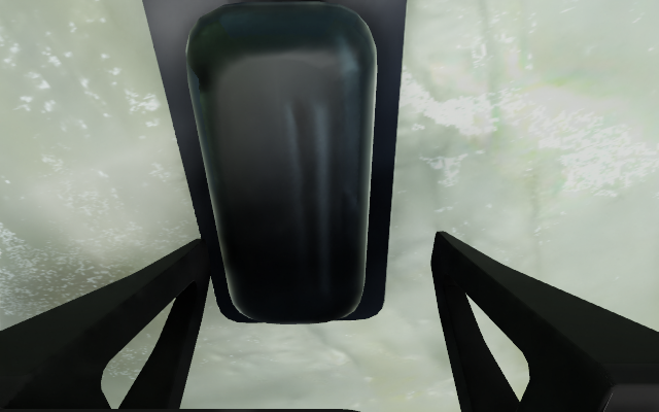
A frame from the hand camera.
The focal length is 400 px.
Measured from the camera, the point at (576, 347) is 6.1 cm away.
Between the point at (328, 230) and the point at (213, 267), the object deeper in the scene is the point at (213, 267).
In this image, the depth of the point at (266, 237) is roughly 12.1 cm.
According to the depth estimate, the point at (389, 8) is 11.3 cm from the camera.
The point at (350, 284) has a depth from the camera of 13.4 cm.
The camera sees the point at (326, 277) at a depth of 13.0 cm.
